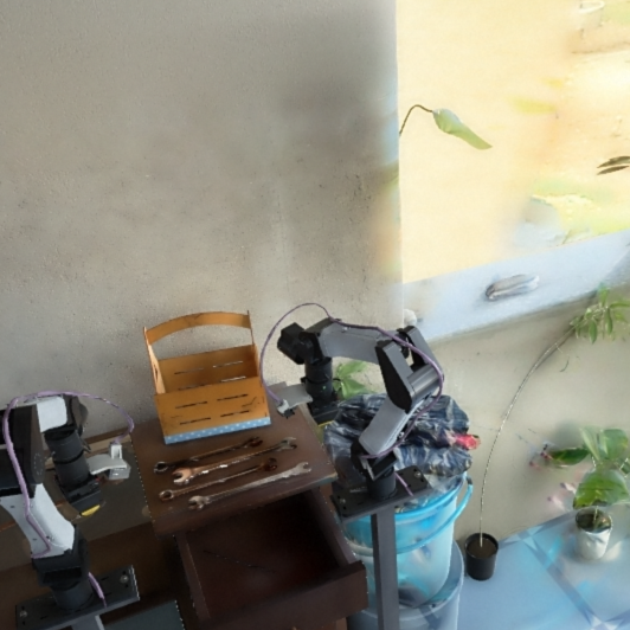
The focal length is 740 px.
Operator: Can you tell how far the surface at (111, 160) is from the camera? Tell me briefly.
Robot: Approximately 1.59 metres.
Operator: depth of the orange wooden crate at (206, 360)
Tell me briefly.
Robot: 1.85 metres or so.
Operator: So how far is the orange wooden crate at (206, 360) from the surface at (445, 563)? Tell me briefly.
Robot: Roughly 0.86 metres.
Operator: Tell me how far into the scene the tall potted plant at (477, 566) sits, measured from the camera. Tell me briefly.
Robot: Maybe 2.51 metres.
